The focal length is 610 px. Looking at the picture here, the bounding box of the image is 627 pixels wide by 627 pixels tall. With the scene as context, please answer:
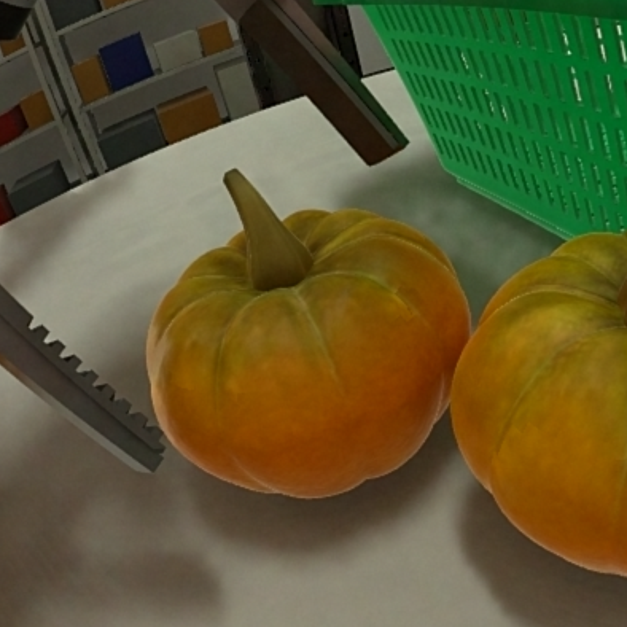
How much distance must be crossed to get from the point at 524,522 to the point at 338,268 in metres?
0.066

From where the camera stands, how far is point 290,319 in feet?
0.387

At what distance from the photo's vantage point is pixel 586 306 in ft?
0.315

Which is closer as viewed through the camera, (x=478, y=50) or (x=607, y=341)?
(x=607, y=341)

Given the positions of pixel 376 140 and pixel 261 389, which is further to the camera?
pixel 376 140

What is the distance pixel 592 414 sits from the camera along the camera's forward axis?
0.264ft

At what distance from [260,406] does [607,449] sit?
0.208 feet

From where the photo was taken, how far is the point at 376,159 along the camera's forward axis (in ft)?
0.525

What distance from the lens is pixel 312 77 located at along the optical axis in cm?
15.0

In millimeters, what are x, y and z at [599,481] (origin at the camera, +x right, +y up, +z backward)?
(41, -24, -79)

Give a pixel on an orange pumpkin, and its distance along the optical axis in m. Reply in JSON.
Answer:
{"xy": [247, 395], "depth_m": 0.115}

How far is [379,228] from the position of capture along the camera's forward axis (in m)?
0.139

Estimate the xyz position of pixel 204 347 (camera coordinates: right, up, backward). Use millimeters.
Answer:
(-22, -7, -121)

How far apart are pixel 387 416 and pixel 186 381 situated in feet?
0.135

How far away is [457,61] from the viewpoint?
0.633ft

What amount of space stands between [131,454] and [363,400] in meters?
0.045

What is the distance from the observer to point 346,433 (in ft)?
0.385

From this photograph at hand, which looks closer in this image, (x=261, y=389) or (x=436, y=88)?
(x=261, y=389)
